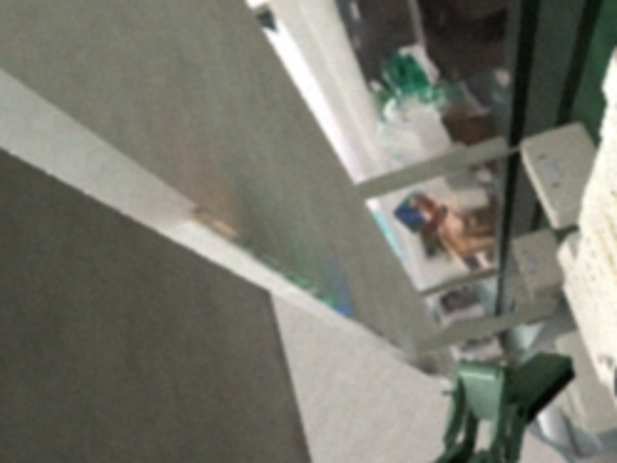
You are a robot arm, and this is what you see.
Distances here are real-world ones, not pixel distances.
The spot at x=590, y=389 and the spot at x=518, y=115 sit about 62.5 cm from each other.
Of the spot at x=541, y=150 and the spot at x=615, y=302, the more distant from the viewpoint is the spot at x=541, y=150.
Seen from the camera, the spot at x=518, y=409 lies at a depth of 39.4 cm.
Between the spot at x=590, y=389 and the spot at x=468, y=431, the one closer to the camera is the spot at x=468, y=431.
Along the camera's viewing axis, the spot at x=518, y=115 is 163.2 cm out.
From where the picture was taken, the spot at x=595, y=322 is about 86.7 cm away.
